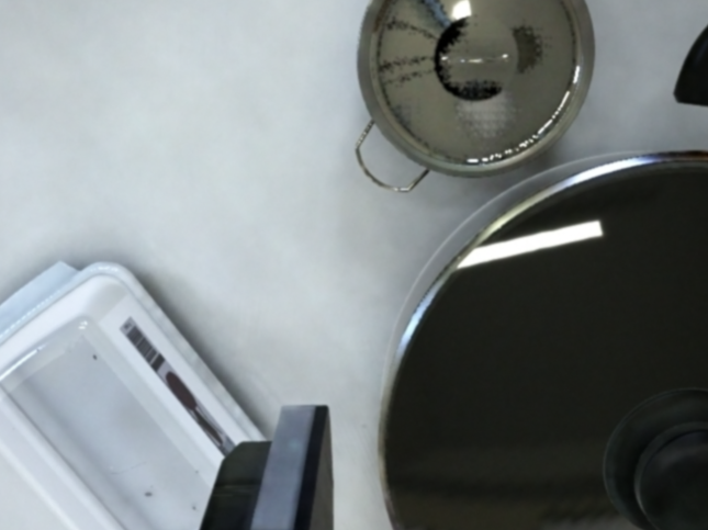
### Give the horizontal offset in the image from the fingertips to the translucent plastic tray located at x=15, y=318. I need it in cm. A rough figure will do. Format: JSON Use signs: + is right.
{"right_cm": -22}

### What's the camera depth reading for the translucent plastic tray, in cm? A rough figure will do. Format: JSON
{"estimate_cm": 55}

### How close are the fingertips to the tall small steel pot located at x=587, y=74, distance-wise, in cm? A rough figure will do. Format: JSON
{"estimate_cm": 33}

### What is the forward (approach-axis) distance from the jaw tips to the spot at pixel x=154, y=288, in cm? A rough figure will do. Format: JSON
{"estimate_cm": 38}

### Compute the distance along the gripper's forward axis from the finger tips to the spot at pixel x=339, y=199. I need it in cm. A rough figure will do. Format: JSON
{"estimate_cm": 39}

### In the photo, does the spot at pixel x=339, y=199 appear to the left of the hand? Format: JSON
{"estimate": true}

